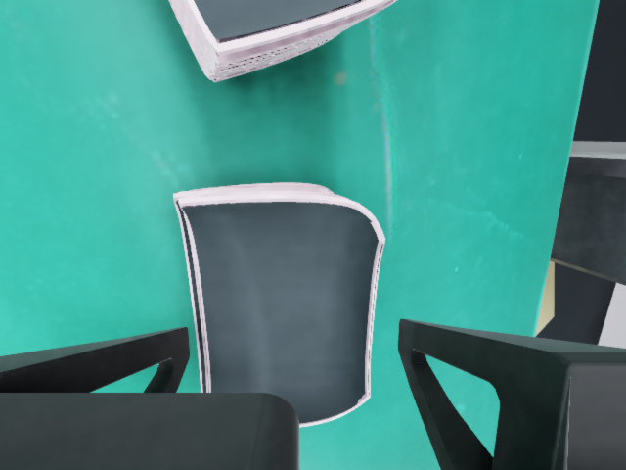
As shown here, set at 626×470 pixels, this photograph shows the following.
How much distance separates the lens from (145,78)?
0.351 feet

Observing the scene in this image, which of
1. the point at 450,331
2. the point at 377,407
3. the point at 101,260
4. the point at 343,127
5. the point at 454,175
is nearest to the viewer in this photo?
the point at 450,331

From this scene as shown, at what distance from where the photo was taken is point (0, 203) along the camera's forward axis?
9.9 centimetres

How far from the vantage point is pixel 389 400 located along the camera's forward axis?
233 mm

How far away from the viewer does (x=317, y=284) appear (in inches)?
4.87

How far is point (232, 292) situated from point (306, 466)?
17.4 centimetres

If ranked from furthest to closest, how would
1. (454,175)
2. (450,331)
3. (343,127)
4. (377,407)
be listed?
(377,407) > (454,175) > (343,127) > (450,331)

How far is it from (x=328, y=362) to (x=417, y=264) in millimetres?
100

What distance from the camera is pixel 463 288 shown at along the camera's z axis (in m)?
0.232

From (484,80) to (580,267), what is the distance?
1.092 feet

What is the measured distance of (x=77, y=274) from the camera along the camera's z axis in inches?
4.55

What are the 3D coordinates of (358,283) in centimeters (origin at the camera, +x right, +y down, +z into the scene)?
(1.8, 2.0, 12.0)

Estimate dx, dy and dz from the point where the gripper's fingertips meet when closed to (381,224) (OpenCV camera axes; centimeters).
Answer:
(4.9, -5.0, 5.2)

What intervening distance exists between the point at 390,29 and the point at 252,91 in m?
0.077

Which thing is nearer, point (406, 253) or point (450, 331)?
point (450, 331)

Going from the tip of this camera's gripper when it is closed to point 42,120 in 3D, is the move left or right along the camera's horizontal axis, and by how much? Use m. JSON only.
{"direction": "left", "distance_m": 0.084}

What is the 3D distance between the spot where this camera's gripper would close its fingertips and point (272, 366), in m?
0.020

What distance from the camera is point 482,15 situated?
6.50 inches

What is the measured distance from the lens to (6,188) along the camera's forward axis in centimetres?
9.9

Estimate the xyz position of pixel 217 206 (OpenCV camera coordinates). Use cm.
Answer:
(-3.1, -0.9, 9.6)

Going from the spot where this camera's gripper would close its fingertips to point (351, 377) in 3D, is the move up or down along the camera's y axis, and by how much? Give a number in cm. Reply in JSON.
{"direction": "down", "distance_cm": 2.0}

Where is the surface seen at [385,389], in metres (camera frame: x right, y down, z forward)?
(0.055, 0.118, 0.227)

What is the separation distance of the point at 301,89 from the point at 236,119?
3.3 cm

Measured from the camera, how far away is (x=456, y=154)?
0.614ft

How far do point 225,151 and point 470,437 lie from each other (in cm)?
13.4

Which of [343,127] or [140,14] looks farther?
[343,127]

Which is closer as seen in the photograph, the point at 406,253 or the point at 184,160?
the point at 184,160
